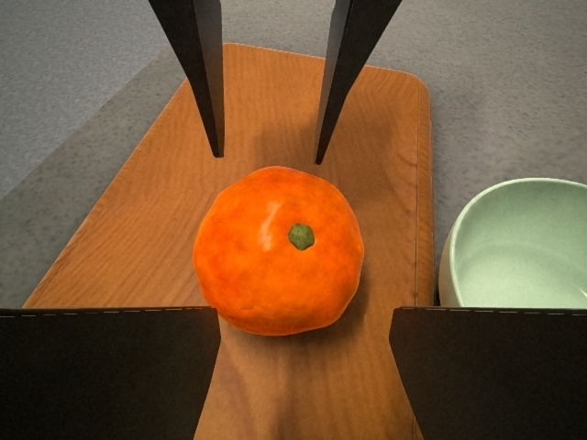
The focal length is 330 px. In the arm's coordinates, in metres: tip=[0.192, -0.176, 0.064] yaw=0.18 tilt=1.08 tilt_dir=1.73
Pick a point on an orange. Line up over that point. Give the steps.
Orange: at (274, 233)
Where the gripper would land: (291, 376)
Error right in the picture ≈ -0.009 m
Error up in the picture ≈ 0.033 m
Picture right, in the arm's axes = (cos(yaw), sin(yaw)) = (cos(0.18), sin(0.18)) = (0.984, 0.179)
Picture up, in the arm's axes = (-sin(yaw), cos(yaw)) = (-0.179, 0.984)
Move = error right × picture right + error up × picture up = -0.009 × (0.984, 0.179) + 0.033 × (-0.179, 0.984) = (-0.015, 0.031) m
Goal = tip + move = (0.192, -0.176) + (-0.015, 0.031) = (0.177, -0.145) m
Length of the move = √((-0.015)² + 0.031²) = 0.034 m
Lined up to begin with (within 0.02 m)? 0.034 ≥ 0.02, so no
